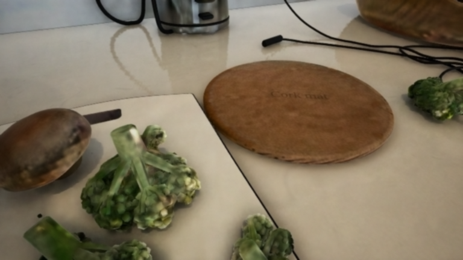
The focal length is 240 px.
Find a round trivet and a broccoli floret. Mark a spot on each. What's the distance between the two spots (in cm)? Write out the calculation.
Round trivet: at (302, 131), depth ≈ 19.9 cm
Broccoli floret: at (437, 96), depth ≈ 22.0 cm
Offset in the image plane ≈ 13.3 cm
Depth offset = 22.0 - 19.9 = 2.1 cm
Distance = √(offset in the image plane² + depth offset²) = √(13.3² + 2.1²) = 13.5 cm
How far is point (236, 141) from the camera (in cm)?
19.3
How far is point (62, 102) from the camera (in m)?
0.244
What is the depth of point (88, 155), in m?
0.171
